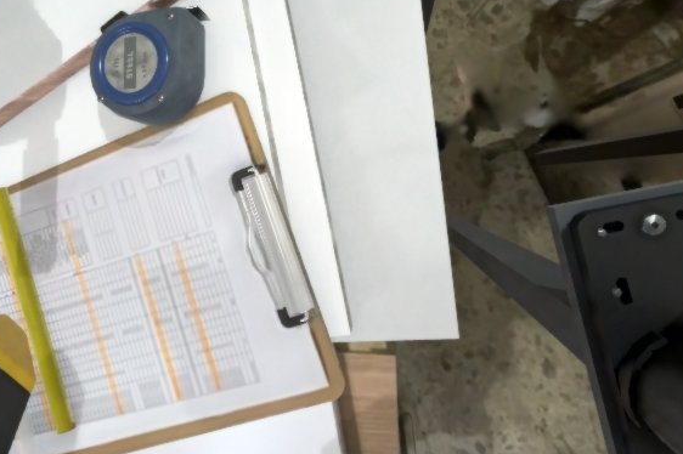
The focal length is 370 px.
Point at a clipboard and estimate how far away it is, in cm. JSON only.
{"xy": [126, 311], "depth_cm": 28.3}
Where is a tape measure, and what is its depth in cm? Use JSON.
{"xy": [158, 88], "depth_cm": 23.4}
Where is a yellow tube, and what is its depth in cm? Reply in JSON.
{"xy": [17, 270], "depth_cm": 29.5}
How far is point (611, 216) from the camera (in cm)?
20.2
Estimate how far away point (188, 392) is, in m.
0.28
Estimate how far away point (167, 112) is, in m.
0.25
